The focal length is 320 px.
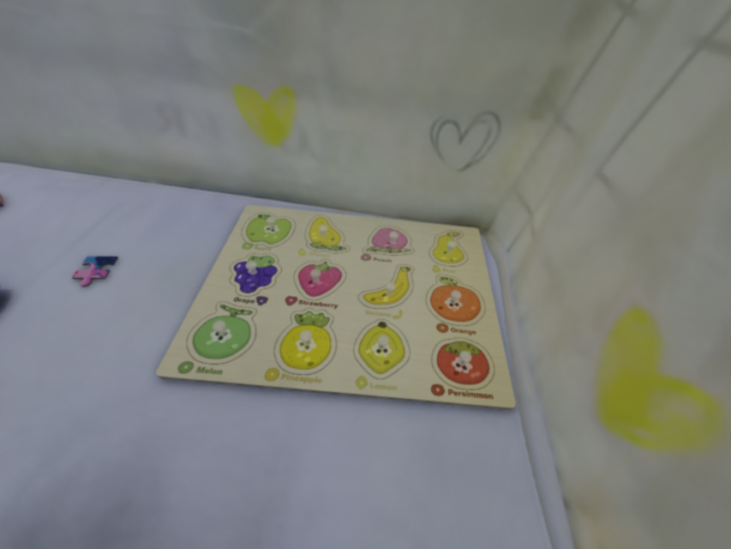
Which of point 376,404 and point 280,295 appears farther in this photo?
point 280,295

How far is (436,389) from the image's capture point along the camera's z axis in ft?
0.891

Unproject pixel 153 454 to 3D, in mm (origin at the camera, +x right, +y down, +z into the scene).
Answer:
(-152, 130, 238)

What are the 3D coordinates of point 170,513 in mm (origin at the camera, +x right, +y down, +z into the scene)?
(-127, 157, 216)

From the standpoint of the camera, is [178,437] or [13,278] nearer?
[178,437]

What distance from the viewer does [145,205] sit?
416mm

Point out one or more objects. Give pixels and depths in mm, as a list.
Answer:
- fruit puzzle board (268, 309): 317 mm

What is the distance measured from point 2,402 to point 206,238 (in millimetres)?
210

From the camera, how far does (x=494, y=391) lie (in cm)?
27.3

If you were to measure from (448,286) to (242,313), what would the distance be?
0.701 ft

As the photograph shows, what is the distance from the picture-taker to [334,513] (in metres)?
0.219

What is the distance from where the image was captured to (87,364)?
0.279 meters

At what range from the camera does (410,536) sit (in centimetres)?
21.2

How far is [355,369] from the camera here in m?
0.280

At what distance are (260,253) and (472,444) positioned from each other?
0.925 feet

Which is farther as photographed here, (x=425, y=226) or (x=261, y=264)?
(x=425, y=226)

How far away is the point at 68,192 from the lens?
0.424 m
